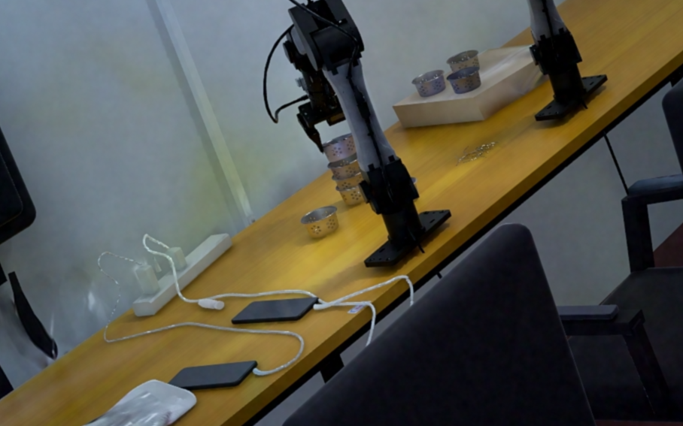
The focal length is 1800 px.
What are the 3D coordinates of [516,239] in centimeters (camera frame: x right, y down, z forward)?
(24.0, 3.6, 246.9)

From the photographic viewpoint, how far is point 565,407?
253.0cm

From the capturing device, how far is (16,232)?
3206 mm

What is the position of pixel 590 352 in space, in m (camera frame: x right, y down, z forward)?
(0.454, 0.255, 3.281)

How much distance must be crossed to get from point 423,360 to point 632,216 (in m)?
1.31

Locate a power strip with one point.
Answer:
(188, 272)

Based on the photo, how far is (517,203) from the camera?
3410 mm

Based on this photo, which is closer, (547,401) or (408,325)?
(408,325)

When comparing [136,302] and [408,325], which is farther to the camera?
[136,302]

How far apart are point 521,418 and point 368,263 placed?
0.76 m

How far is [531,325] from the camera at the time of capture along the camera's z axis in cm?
247.9

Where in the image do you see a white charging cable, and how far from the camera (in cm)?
(254, 371), 292.0 cm

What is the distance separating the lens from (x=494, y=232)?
8.167 ft

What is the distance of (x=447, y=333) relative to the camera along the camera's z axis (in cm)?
233.3

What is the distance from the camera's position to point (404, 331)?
2.28 m

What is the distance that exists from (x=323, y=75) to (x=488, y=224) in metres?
0.42

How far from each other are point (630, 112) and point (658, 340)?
0.63 m

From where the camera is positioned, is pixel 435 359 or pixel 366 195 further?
pixel 366 195

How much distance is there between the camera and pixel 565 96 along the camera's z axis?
3.62 meters
